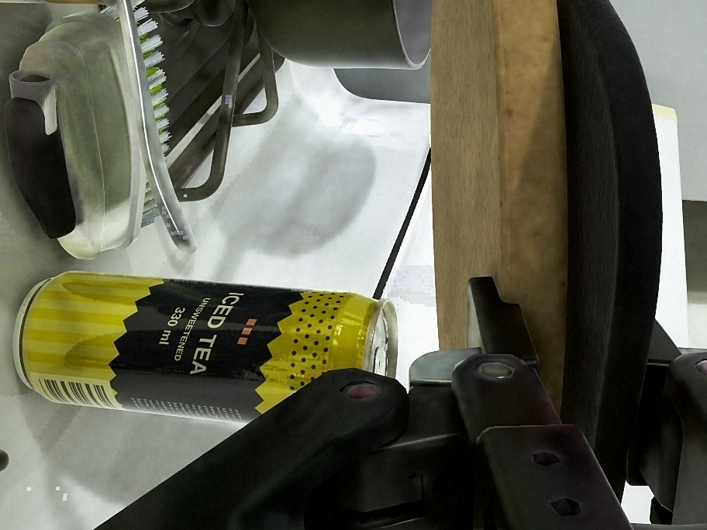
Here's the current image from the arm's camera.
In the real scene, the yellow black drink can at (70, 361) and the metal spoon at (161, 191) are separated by 4.5 inches, point to point.
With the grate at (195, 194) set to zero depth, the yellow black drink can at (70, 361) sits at -4.3 inches.
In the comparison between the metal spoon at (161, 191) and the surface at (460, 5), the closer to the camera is the surface at (460, 5).
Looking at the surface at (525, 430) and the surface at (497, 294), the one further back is the surface at (497, 294).
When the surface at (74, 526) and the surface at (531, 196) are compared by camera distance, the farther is the surface at (74, 526).
